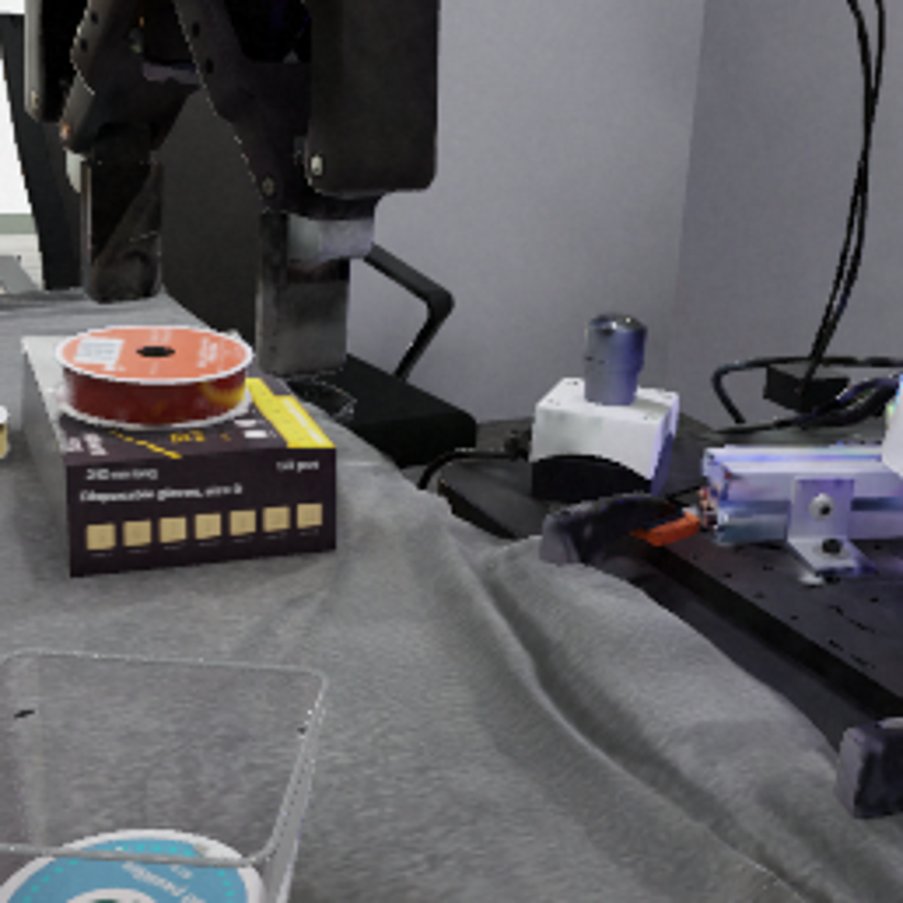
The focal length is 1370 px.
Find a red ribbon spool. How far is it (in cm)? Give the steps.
Pixel: (155, 365)
Endpoints: (63, 378), (245, 378)
Apparent span = 245 - 63 = 182 px
Physical span: about 8.9 cm
Depth = focal length * physical span / apparent span = 1370 * 8.9 / 182 = 67.0 cm
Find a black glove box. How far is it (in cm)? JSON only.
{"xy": [141, 519], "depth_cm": 65.8}
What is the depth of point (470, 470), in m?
0.836
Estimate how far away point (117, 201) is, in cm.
37.7
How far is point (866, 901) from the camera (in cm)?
44.7
